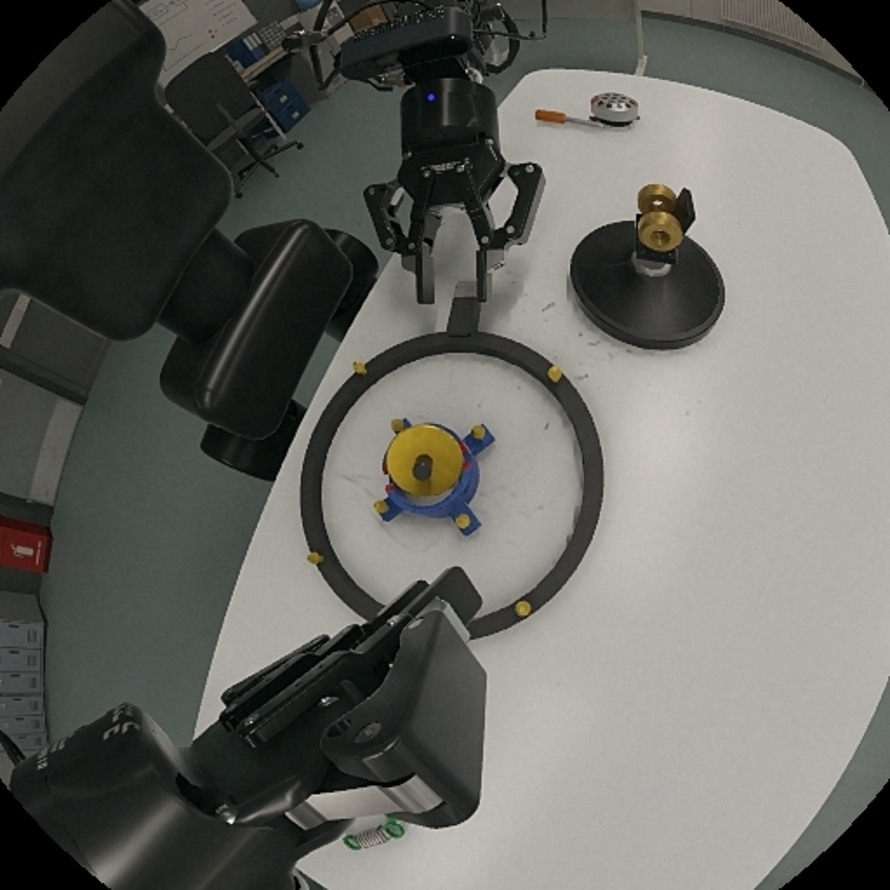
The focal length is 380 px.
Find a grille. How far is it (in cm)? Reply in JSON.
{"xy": [602, 105], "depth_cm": 31.2}
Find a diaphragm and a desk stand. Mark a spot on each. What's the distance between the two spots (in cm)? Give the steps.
Diaphragm: at (407, 456), depth ≈ 24.5 cm
Desk stand: at (673, 296), depth ≈ 23.5 cm
Offset in the image plane ≈ 22.7 cm
Depth offset = 24.5 − 23.5 = 1.0 cm
Total distance = √(offset in the image plane² + depth offset²) = √(22.7² + 1.0²) = 22.7 cm
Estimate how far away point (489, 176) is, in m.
0.220
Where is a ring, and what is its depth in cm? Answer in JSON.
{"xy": [564, 569], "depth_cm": 21.9}
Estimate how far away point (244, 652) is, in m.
0.285
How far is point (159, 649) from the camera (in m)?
1.247
